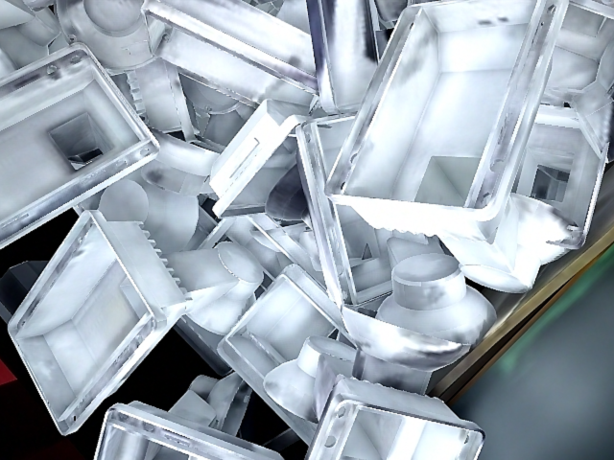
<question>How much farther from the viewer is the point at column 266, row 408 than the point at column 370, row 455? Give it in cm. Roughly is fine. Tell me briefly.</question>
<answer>The gap is 22 centimeters.</answer>
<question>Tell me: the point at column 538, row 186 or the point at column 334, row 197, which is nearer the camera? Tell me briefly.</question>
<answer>Closer: the point at column 334, row 197</answer>
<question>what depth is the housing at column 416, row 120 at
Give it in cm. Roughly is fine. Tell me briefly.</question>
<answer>Somewhere near 35 centimeters.</answer>
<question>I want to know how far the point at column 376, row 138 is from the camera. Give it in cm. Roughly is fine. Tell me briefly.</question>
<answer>It's roughly 32 centimeters from the lens.</answer>
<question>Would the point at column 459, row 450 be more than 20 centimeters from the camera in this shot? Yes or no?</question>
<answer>Yes.</answer>
